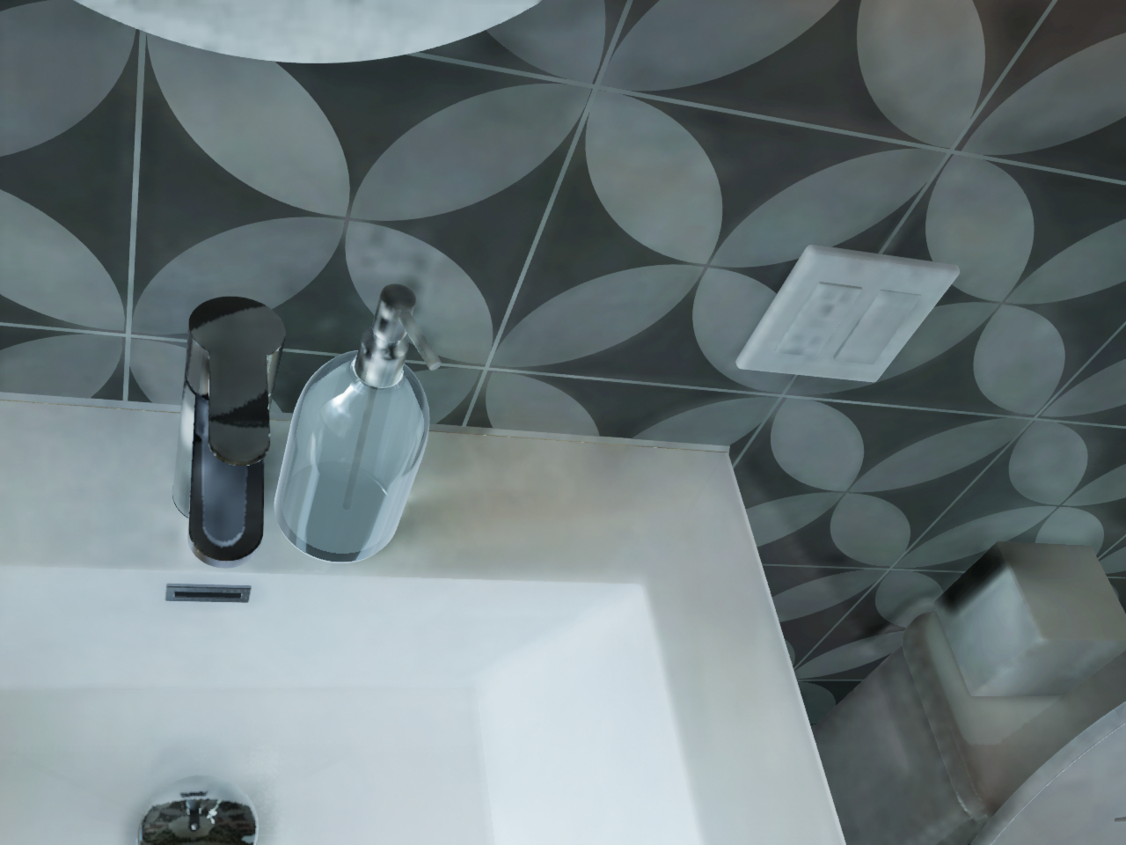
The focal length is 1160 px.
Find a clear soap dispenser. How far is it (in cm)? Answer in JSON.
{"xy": [339, 409], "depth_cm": 62.4}
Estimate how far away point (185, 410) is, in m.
0.637
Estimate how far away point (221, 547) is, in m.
0.574
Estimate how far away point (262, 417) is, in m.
0.569
